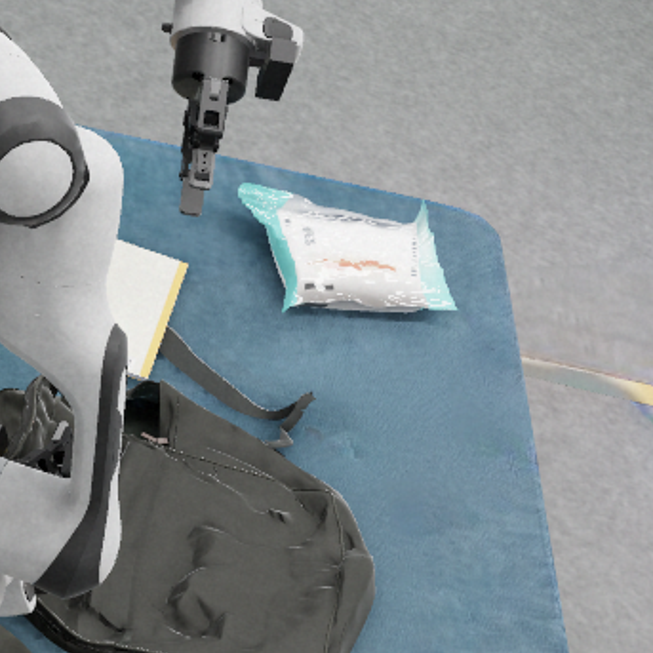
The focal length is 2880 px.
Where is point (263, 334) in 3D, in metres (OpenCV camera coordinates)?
(-0.069, 0.008, 3.183)

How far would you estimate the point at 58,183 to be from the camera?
2.219m

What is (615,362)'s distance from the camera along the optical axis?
4.627 meters

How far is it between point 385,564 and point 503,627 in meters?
0.138

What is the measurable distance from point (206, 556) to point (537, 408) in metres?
1.698

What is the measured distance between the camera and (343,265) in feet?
10.604

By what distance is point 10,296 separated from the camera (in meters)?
2.349

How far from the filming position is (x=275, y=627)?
2809 millimetres

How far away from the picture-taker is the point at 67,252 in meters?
2.330

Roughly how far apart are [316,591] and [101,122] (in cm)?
196.2

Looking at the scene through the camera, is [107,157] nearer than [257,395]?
Yes

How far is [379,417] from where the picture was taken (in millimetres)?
3134

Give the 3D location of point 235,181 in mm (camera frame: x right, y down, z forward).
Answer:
(-107, -169, 3375)

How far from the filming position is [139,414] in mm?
3023

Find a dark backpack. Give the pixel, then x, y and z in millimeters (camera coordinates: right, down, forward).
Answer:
(231, 593), at (-94, 262, 2824)

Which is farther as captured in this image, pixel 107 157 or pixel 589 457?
pixel 589 457

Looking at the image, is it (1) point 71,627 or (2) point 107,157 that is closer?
(2) point 107,157

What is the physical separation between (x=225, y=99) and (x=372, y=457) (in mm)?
472
